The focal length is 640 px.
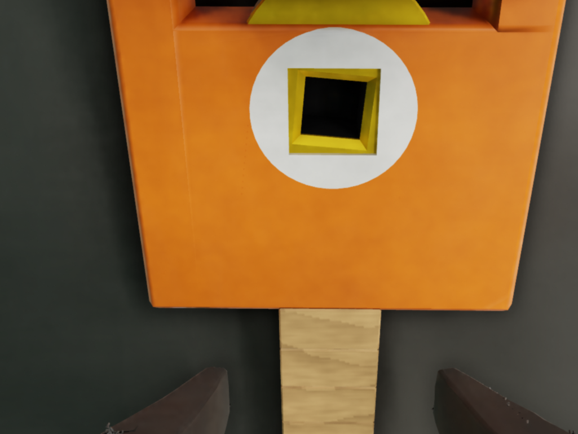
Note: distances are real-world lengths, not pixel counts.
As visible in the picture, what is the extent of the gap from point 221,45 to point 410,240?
4.3cm

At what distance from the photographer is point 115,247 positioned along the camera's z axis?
125 millimetres

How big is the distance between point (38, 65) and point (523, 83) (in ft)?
0.256

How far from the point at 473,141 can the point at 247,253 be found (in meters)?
0.041

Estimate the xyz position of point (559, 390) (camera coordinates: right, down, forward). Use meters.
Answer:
(0.059, 0.038, 0.137)

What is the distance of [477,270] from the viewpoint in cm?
10.6

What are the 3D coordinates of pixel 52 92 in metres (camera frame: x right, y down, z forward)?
(-0.040, -0.021, 0.110)

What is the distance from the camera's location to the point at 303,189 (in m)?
0.101

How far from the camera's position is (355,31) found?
89 millimetres

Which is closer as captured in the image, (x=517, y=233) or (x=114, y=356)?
(x=517, y=233)

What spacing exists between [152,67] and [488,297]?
0.067 meters

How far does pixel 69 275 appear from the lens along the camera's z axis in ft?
0.421

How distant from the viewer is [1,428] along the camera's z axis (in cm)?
14.9

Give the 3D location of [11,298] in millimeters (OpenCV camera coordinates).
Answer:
(-56, 16, 132)

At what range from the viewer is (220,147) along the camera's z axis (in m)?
0.098

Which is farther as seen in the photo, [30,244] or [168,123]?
[30,244]

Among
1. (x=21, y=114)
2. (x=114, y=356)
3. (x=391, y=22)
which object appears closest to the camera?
(x=391, y=22)

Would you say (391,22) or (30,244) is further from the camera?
(30,244)

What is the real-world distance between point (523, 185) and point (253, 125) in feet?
0.141

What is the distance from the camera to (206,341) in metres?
0.135

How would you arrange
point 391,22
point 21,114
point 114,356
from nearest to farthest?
1. point 391,22
2. point 21,114
3. point 114,356

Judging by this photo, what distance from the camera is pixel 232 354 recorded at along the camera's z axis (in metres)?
0.136
